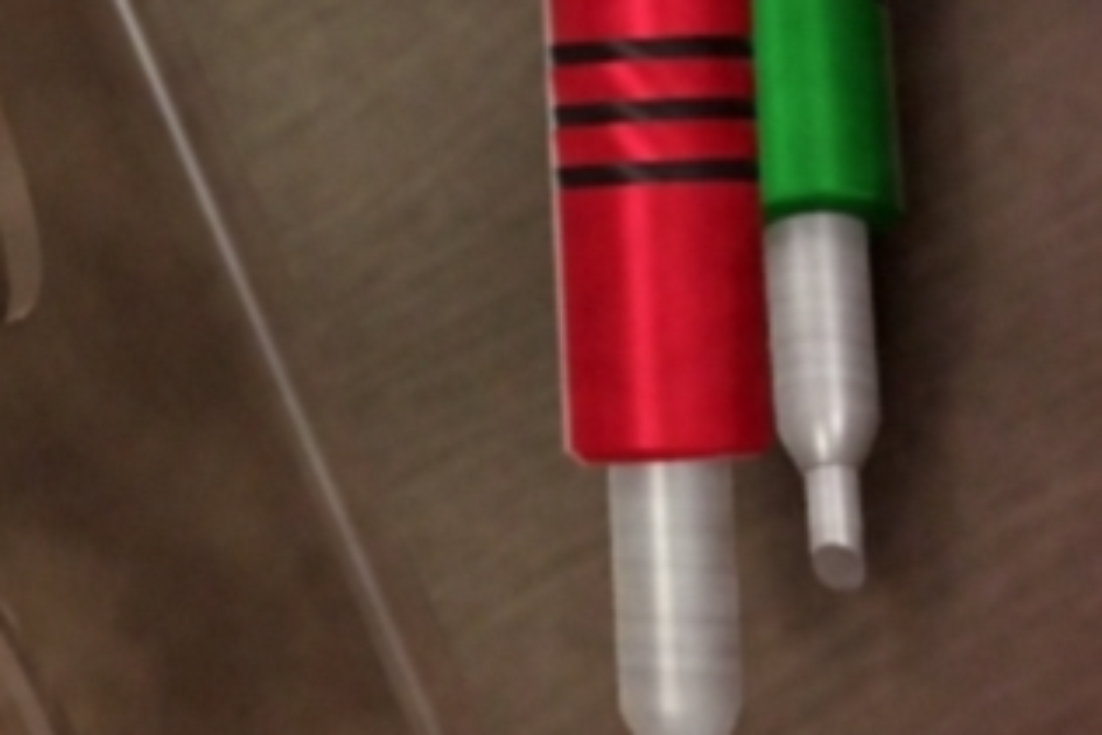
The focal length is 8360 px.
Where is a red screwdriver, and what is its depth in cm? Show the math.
Pixel: (662, 369)
Opposite edges: (556, 253), (762, 243)
Size in the image = √((762 − 556)² + (253 − 243)²) = 206 px
Real size ≈ 1.3 cm
Distance = focal length × real size ÷ size in the image = 8360 × 1.3 ÷ 206 = 52.8 cm
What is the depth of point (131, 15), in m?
0.70
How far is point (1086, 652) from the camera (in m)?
0.64
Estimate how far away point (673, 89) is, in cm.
54.1
